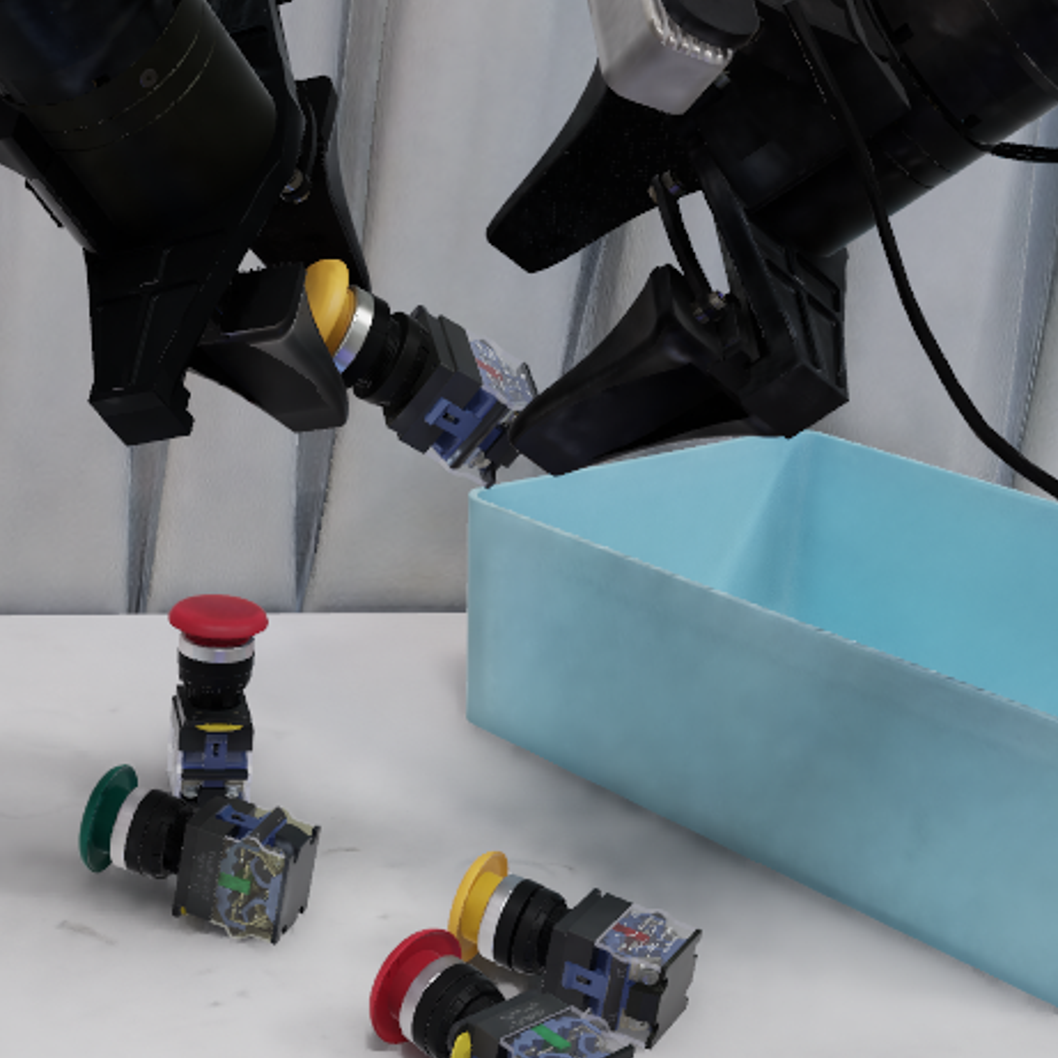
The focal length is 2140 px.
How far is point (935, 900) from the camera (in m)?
0.75
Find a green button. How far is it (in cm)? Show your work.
Pixel: (253, 889)
Edge pixels: (80, 824), (309, 885)
Apparent span = √((309 - 80)² + (885 - 824)²) = 237 px
True span ≈ 8.1 cm
Distance = focal length × true span / apparent span = 2140 × 8.1 / 237 = 73.1 cm
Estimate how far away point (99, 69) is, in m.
0.52
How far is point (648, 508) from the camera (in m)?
0.98
